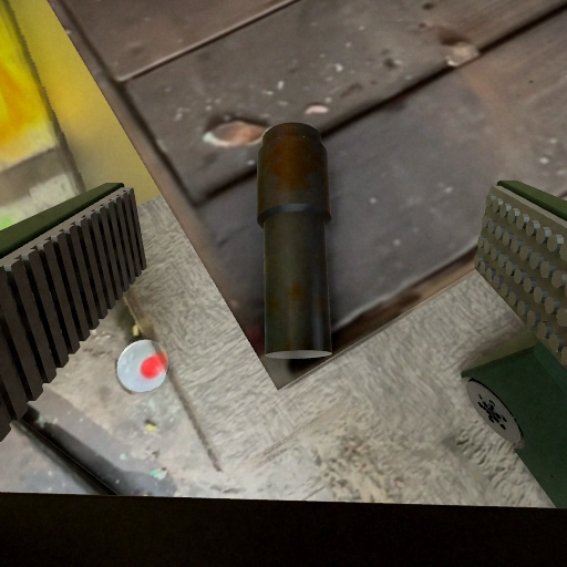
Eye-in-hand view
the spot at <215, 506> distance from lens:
2.5 cm
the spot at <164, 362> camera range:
87.4 cm
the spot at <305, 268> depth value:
17.1 cm
